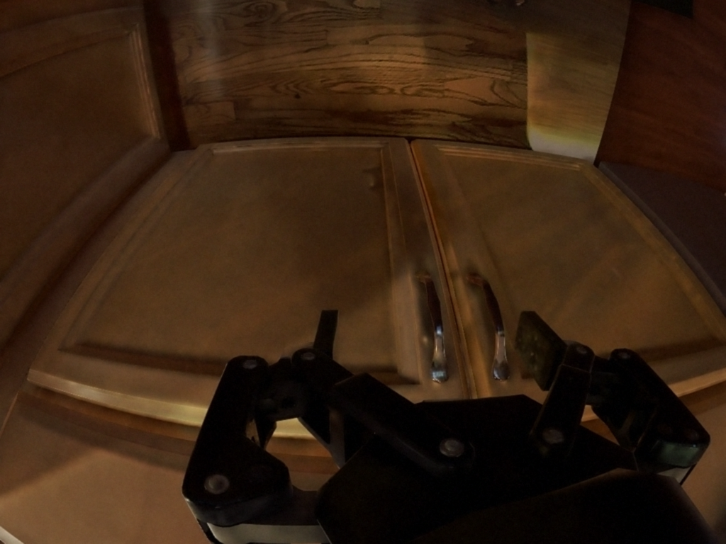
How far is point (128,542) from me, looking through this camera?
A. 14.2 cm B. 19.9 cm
A
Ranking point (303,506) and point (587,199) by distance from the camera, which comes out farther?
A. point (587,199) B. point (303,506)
A
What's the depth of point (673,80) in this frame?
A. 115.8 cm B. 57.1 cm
B
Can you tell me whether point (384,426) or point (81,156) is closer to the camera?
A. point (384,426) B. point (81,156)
A
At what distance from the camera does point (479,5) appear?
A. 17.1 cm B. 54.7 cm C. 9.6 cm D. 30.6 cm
B
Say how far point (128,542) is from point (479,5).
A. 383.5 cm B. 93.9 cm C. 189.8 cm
B
